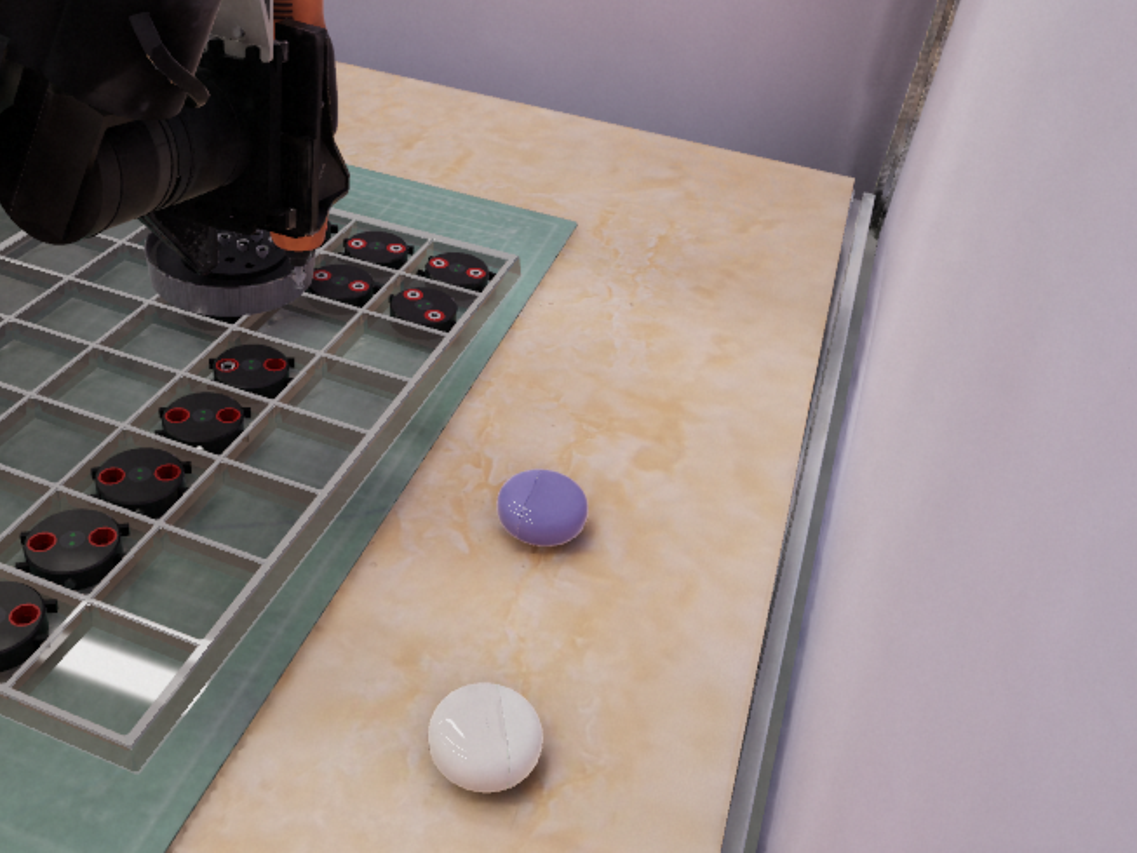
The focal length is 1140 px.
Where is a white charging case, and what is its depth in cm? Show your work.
Location: (479, 758)
Endpoints: (428, 737), (543, 737)
Apparent size = 543 − 428 = 115 px
Actual size ≈ 4.9 cm
Distance = focal length × actual size ÷ apparent size = 1140 × 4.9 ÷ 115 = 48.6 cm
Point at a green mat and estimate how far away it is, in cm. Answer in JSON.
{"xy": [82, 798], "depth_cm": 46.7}
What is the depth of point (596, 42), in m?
1.122
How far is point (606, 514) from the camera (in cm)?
64.0
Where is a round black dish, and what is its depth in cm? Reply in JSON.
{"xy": [202, 298], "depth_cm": 71.7}
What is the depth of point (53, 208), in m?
0.449
